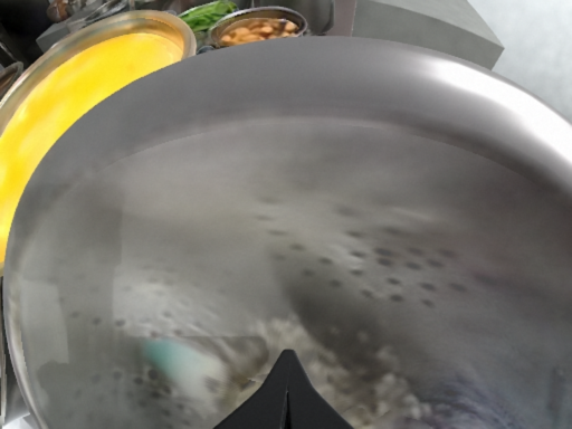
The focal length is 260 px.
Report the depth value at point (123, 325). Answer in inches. roughly 3.9 inches
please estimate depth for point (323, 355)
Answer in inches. roughly 4.4 inches
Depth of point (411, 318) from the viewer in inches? roughly 3.6 inches
